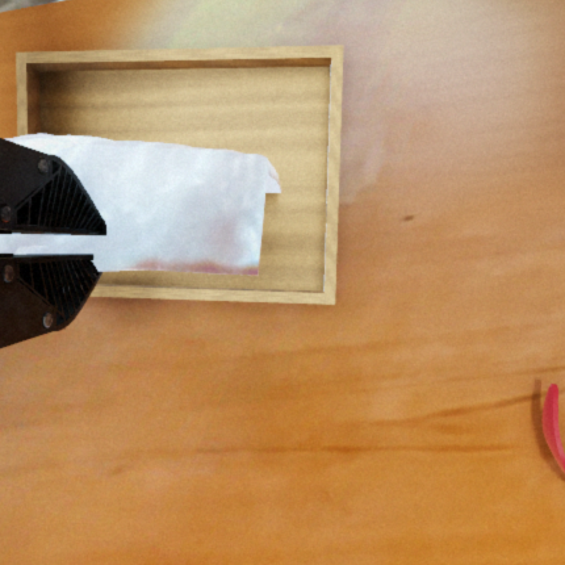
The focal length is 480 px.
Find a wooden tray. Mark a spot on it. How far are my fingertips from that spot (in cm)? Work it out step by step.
Where the fingertips would meet: pixel (78, 258), depth ≈ 19.3 cm
Wooden tray: pixel (334, 124), depth ≈ 33.2 cm
Ahead = object depth − fingertip depth = 33.2 − 19.3 = 13.9 cm
Right of the fingertips ≈ 12.4 cm
Down from the fingertips ≈ -10.1 cm
Straight-line distance = √(ahead² + right² + down²) = √(13.9² + 12.4² + (-10.1)²) = 21.2 cm
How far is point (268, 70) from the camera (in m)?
0.351
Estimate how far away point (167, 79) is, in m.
0.359
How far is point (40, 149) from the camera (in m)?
0.196
